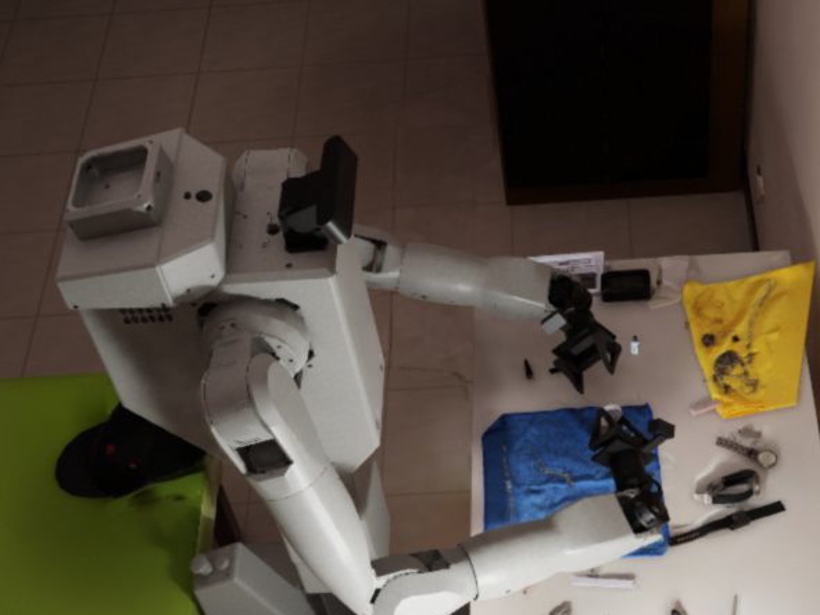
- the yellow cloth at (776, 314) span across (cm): 21
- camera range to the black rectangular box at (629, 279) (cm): 296
